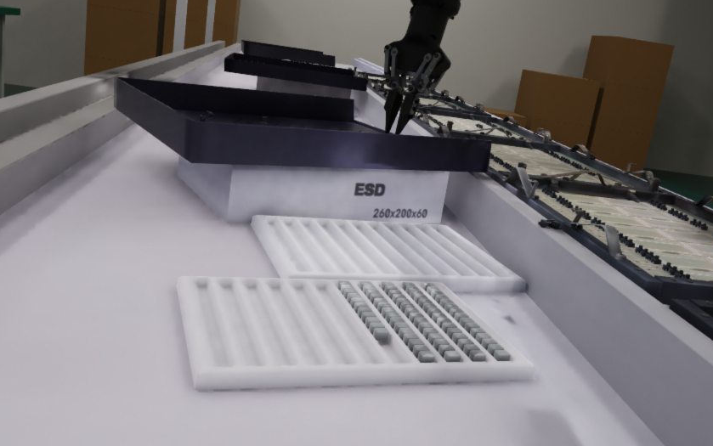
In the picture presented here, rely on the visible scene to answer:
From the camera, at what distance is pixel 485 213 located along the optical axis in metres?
0.75

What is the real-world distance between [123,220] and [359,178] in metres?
0.24

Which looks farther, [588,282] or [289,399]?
[588,282]

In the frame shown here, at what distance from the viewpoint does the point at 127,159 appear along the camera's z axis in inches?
35.45

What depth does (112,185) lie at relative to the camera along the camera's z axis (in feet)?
2.50

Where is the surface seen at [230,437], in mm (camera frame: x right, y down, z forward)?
(-62, 105, 340)

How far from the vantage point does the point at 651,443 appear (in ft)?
1.29

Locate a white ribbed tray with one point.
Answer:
(401, 338)

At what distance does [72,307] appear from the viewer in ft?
1.49

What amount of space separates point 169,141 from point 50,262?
0.20 meters

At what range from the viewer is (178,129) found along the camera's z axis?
0.66 meters

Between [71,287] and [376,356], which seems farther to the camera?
[71,287]

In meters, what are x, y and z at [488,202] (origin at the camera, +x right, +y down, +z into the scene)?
(0.142, -0.022, 0.742)

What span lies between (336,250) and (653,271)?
0.26 meters

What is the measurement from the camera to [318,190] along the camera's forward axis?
2.370 ft

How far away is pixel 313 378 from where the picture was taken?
0.40 meters

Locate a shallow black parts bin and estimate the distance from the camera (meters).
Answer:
(299, 140), 0.681 meters

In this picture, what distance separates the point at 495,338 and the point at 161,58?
1.91 meters

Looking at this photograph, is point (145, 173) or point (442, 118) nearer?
point (145, 173)
